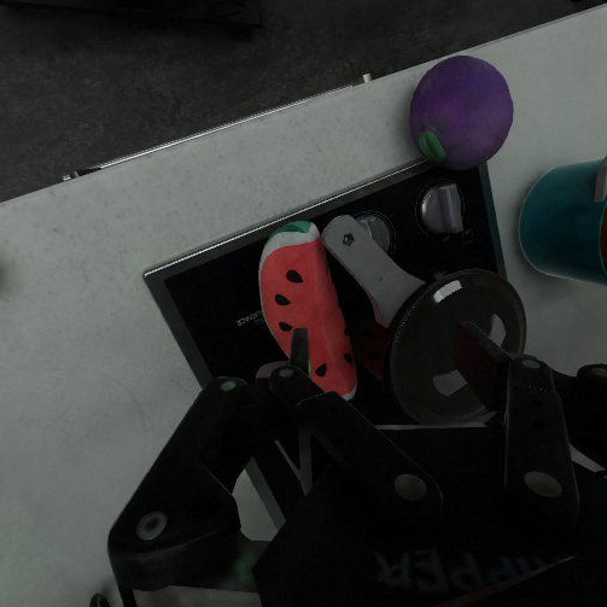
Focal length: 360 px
Let me know whether the purple plushie at [451, 103] is farther from the camera than 30 cm. Answer yes or no. -> No.
What depth would a depth sensor at the camera report for the hob knob at [436, 211]? [cm] -> 30.1 cm.
What's the distance to the surface at [115, 211] from the camera position? [cm] -> 23.3 cm.
What's the z-distance of the surface at [11, 356] from the camera? [cm] -> 23.4 cm.
